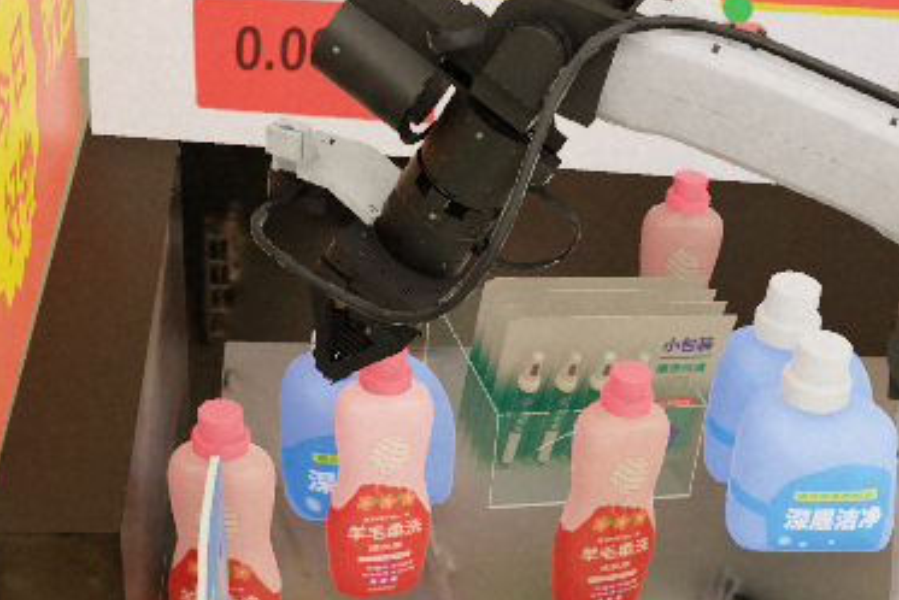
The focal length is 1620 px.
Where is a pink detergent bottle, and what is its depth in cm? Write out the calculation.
Position in the image: (398, 512)
Opposite edges: (335, 486), (426, 488)
Size in the image = √((426 − 335)² + (488 − 486)²) = 91 px
Actual size ≈ 6.5 cm
Depth = focal length × actual size ÷ size in the image = 1620 × 6.5 ÷ 91 = 115.7 cm
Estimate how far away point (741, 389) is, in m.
1.280
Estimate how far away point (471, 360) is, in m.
1.303
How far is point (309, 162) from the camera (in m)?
0.909
